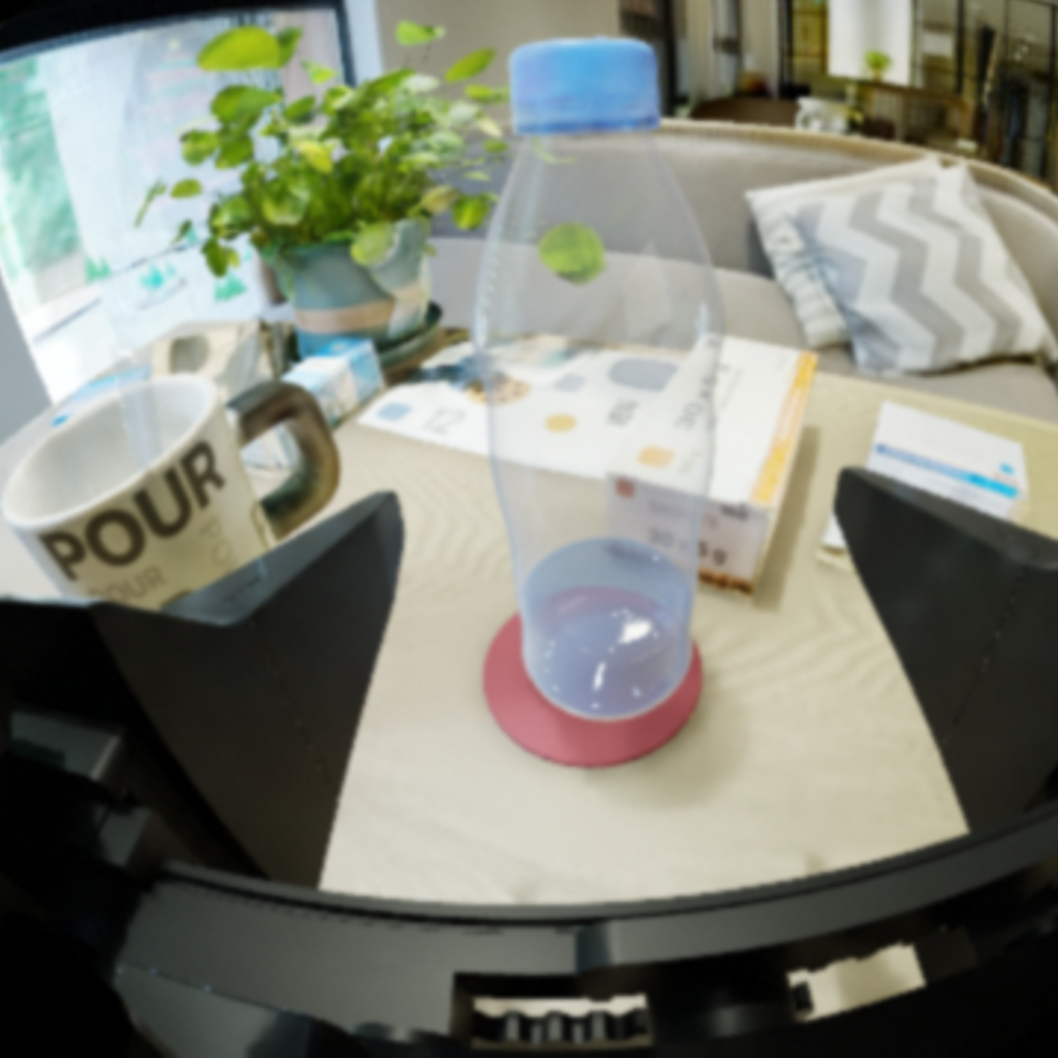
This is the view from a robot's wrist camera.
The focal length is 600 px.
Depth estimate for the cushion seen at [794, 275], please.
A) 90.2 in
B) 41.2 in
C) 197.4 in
B

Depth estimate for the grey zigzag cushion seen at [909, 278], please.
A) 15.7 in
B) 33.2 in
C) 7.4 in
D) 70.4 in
B

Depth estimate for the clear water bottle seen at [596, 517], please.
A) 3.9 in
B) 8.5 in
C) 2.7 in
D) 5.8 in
D

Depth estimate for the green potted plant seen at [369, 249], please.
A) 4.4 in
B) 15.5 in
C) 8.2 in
B

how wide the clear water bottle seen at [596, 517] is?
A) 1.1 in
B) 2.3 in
B

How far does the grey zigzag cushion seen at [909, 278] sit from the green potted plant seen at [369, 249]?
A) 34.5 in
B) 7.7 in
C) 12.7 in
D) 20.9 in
A

